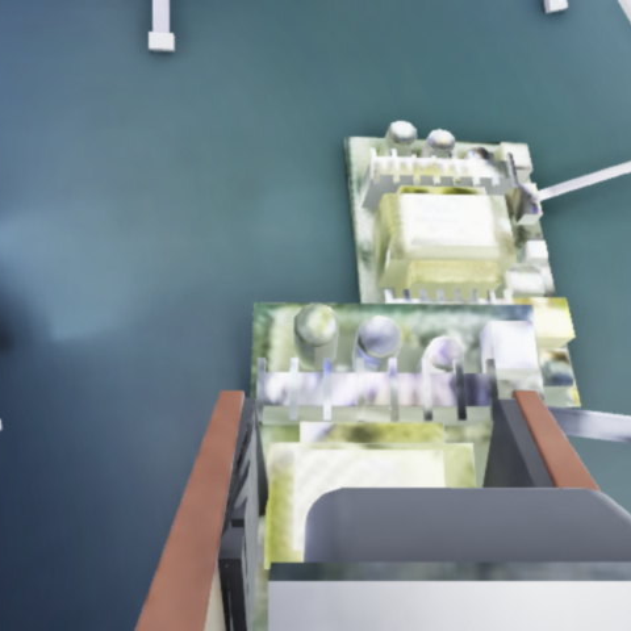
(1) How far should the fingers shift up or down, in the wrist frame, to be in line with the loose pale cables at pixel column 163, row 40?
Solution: 2.1 inches up in the tool frame.
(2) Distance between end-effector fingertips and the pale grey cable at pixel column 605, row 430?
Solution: About 2.3 inches straight-line.
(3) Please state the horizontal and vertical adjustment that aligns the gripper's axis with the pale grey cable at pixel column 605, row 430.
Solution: Move the gripper 2.1 inches to the right and 0.5 inches down.
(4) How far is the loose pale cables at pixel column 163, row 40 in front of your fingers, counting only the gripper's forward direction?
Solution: Still 6.8 inches.
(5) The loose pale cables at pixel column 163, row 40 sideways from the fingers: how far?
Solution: That's 2.7 inches to the left.
